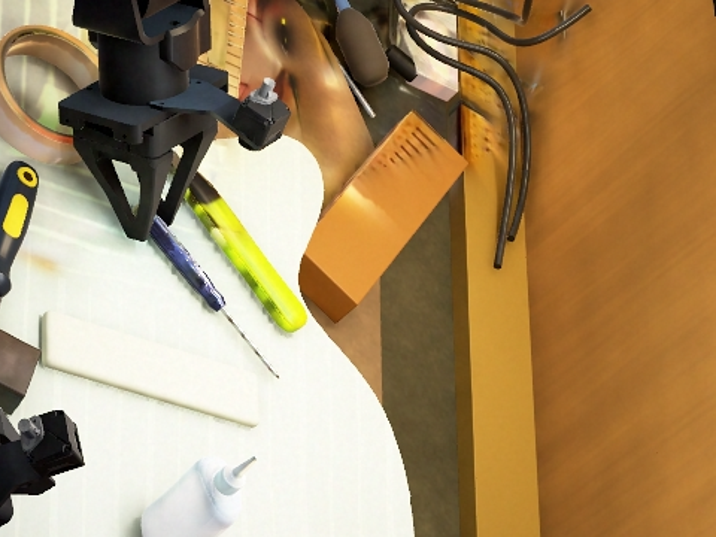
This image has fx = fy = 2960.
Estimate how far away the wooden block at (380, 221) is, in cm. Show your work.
True size ≈ 6.3 cm
Edge pixels: (340, 189), (407, 242)
Apparent size = √((407 − 340)² + (242 − 189)²) = 85 px
Depth = focal length × true size / apparent size = 2960 × 6.3 / 85 = 219.4 cm
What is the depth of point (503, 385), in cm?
218.7
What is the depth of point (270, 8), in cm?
226.8
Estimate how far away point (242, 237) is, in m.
1.95
